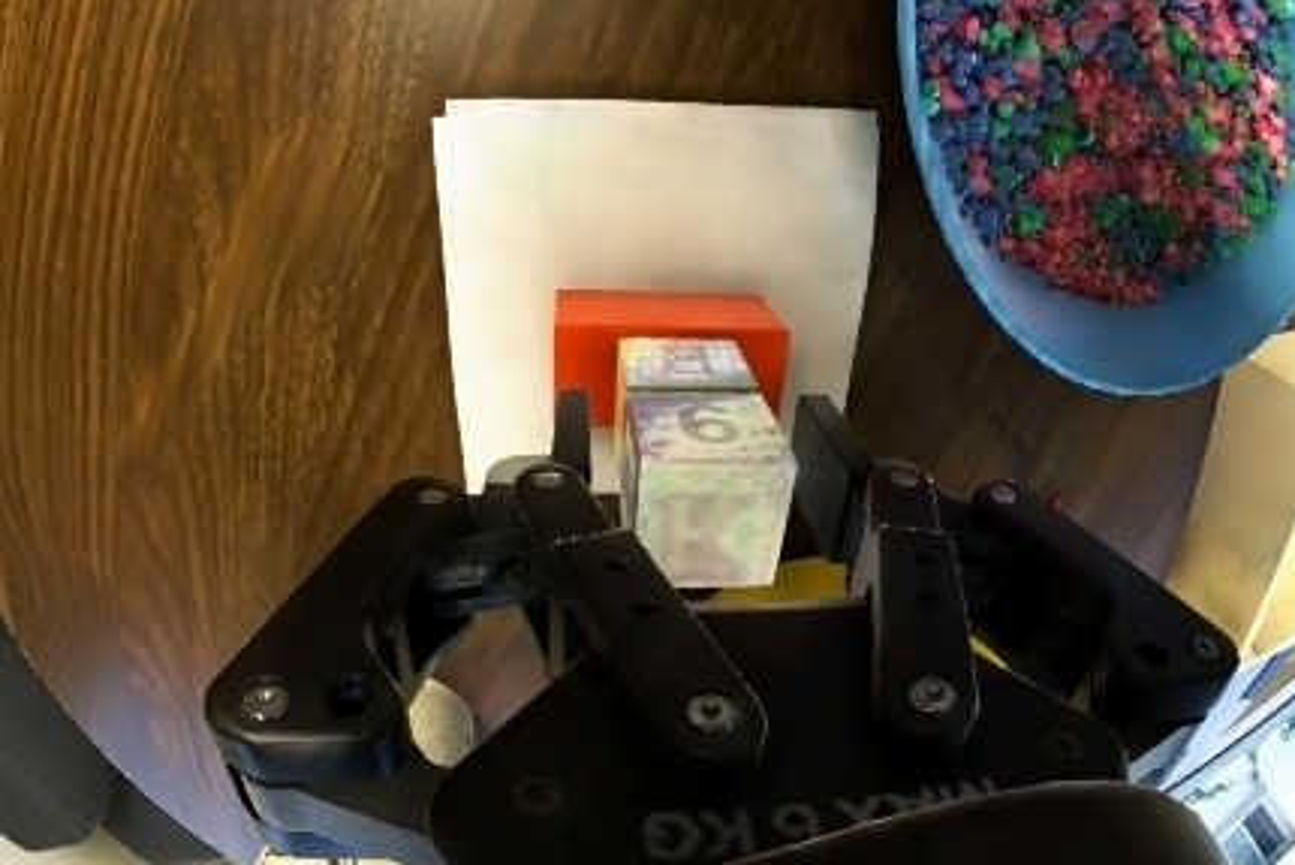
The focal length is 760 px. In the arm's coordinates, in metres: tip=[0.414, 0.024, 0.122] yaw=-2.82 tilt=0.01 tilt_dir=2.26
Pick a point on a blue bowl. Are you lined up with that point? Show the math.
Blue bowl: at (1218, 311)
Going straight down, the gripper lands at: (675, 384)
Gap right in the picture ≈ 0.163 m
Gap up in the picture ≈ 0.032 m
Picture right, in the arm's axes = (cos(yaw), sin(yaw)) = (cos(-2.82), sin(-2.82)) = (-0.949, -0.316)
Picture up, in the arm's axes = (-sin(yaw), cos(yaw)) = (0.316, -0.949)
Move = gap right * picture right + gap up * picture up = 0.163 * (-0.949, -0.316) + 0.032 * (0.316, -0.949) = (-0.145, -0.082) m
Goal = tip + move = (0.414, 0.024) + (-0.145, -0.082) = (0.269, -0.058) m
Distance to move = sqrt((-0.145)^2 + (-0.082)^2) = 0.167 m
Lined up (within 0.02 m)? 0.167 >= 0.02, so no
